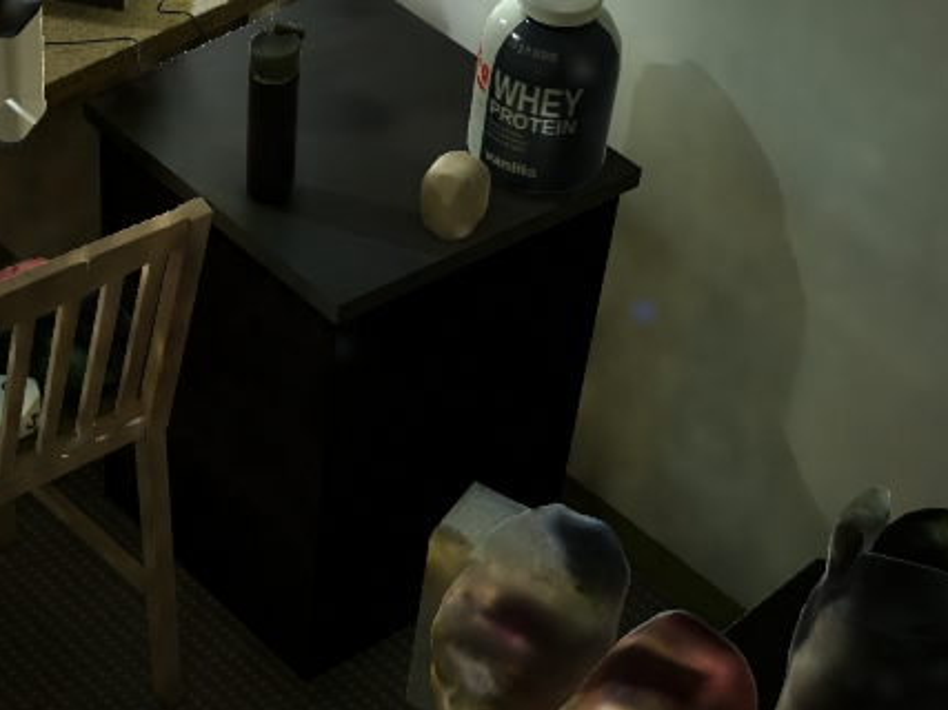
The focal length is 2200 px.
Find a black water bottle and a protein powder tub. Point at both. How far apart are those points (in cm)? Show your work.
Black water bottle: pixel (280, 143), depth ≈ 297.4 cm
Protein powder tub: pixel (529, 45), depth ≈ 298.4 cm
Offset across the image ≈ 36.2 cm
Depth offset = 298.4 − 297.4 = 1.0 cm
Total distance = √(offset across the image² + depth offset²) = √(36.2² + 1.0²) = 36.2 cm
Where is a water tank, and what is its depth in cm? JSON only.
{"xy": [1, 92], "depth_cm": 297.4}
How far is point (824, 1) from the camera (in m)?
2.90
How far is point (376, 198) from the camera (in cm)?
309.2
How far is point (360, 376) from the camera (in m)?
3.09
